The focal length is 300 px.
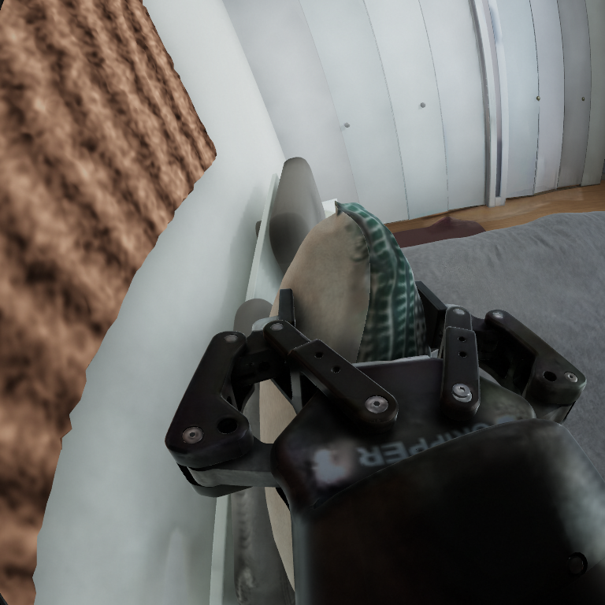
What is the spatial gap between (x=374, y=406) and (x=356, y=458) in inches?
0.57

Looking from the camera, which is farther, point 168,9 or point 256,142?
point 256,142

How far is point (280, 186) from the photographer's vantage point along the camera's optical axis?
3.102 feet

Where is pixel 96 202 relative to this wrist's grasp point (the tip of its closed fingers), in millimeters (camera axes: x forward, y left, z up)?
(216, 358, 157)

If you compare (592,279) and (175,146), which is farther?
(592,279)

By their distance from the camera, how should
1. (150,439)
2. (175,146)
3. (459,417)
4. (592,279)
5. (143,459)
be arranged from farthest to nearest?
(592,279) > (175,146) > (150,439) > (143,459) > (459,417)

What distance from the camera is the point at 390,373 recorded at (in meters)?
0.095

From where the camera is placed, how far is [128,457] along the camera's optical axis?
1.256ft

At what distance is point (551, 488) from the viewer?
0.028m

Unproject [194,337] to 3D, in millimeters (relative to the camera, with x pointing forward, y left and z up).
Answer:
(653, 243, -79)

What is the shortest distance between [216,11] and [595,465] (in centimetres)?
256.1

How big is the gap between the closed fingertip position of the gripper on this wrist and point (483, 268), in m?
1.244

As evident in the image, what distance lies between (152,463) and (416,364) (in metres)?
0.513

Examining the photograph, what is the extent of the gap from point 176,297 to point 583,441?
4.125ft

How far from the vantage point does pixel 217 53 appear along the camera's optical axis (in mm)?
1029

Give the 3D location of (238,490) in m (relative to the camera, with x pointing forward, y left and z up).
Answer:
(0.081, 0.020, -0.059)

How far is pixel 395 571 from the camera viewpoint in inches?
1.10

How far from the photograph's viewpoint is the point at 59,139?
30.5 centimetres

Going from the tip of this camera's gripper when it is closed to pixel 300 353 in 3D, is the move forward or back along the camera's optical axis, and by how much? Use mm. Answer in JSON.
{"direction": "back", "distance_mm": 76}

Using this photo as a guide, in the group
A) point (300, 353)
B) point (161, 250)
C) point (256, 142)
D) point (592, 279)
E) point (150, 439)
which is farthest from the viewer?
point (256, 142)

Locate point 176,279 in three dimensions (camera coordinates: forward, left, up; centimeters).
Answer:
(62.4, 27.5, 5.1)

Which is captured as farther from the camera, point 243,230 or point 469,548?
point 243,230

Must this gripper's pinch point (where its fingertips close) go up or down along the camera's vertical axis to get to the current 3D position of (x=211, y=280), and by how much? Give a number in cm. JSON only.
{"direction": "up", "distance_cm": 5.5}

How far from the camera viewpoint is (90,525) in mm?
263

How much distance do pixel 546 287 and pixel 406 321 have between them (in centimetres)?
128.0

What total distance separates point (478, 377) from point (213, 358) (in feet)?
0.289

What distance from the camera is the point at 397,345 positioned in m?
0.127
